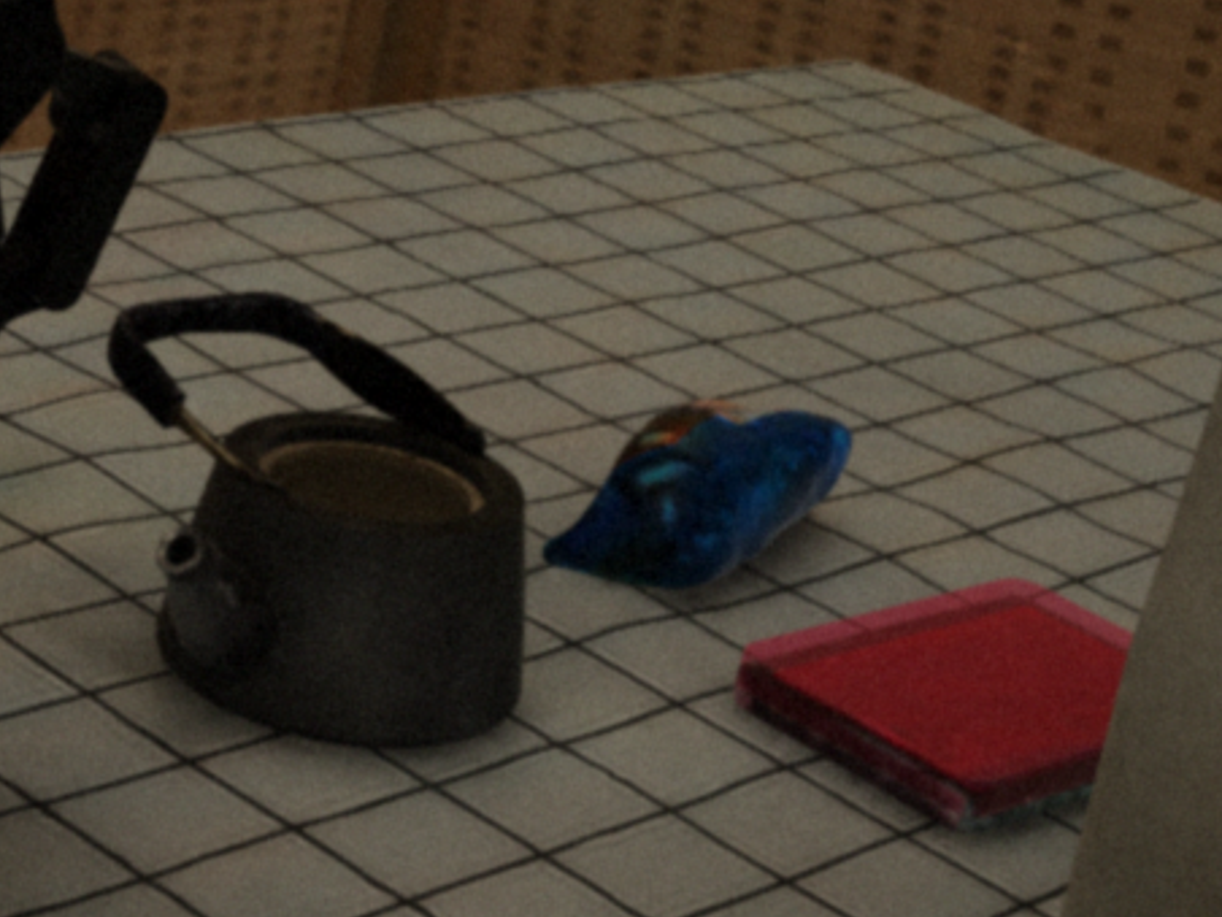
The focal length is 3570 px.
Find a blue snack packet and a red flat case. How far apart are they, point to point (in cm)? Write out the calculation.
Blue snack packet: at (720, 504), depth: about 101.1 cm
Red flat case: at (977, 739), depth: about 92.3 cm
Gap across the image: about 8.0 cm
Depth gap = 101.1 - 92.3 = 8.8 cm
Total distance = sqrt(gap across the image^2 + depth gap^2) = sqrt(8.0^2 + 8.8^2) = 11.9 cm
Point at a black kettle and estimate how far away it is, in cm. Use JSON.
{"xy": [317, 639], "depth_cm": 88.3}
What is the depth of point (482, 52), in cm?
191.8
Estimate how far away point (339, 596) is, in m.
0.881
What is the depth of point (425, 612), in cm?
88.5
